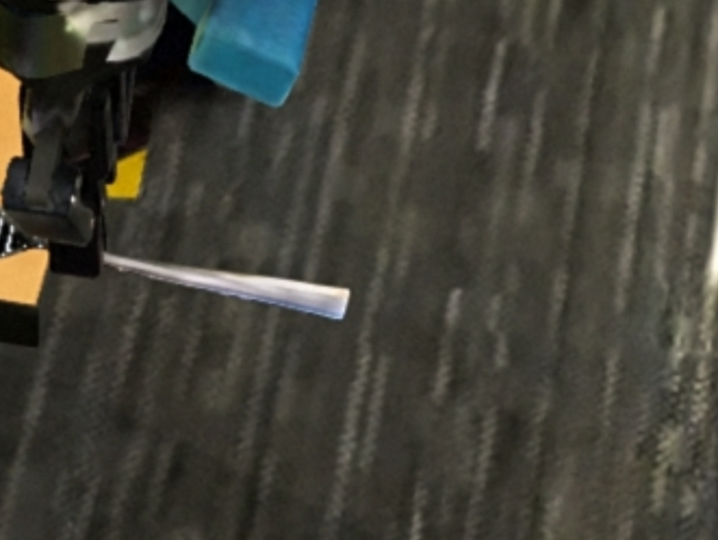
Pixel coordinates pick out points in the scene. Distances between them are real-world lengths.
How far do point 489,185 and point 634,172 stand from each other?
110 millimetres

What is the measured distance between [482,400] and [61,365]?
29.2 cm

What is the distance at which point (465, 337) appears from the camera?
8.651 feet

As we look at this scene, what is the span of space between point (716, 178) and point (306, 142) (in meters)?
0.303

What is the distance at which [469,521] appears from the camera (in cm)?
251.3

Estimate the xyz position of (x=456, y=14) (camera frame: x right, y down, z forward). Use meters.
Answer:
(0.075, -0.196, 2.884)

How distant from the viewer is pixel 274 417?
101.28 inches

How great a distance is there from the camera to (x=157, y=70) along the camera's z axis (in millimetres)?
2780

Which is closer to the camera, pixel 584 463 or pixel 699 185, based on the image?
pixel 584 463

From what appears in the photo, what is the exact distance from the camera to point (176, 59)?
9.109ft

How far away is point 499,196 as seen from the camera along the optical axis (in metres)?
2.741

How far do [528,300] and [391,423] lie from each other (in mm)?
159

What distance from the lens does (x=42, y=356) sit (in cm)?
260.2

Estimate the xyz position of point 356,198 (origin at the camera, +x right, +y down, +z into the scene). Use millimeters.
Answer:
(-2, -52, 2732)

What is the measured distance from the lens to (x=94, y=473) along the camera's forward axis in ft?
8.291

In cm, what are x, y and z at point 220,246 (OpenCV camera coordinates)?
(-9.9, -1.7, 268.9)

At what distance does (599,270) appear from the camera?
105.97 inches

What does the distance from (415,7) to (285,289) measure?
4.426 ft

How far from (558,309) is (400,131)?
212 mm
